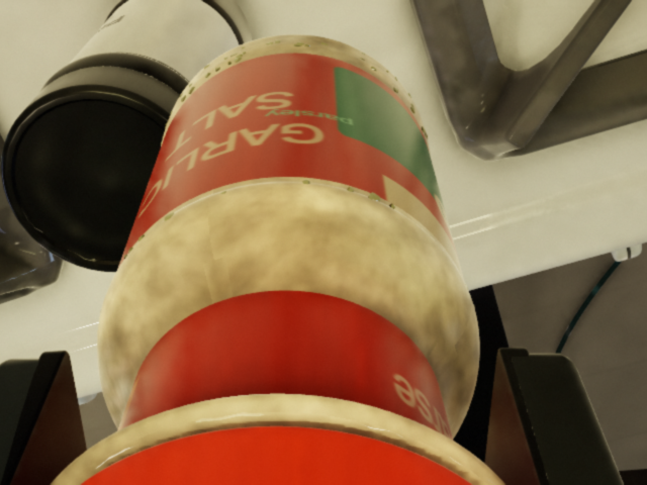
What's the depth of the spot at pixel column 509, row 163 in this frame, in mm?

304 mm.

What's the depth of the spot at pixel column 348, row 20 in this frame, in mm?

282 mm.

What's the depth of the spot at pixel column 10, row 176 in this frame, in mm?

193 mm.

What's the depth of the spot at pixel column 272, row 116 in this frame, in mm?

115 mm.

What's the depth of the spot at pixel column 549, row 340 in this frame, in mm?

1454 mm.

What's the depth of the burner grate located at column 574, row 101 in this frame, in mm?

286 mm.

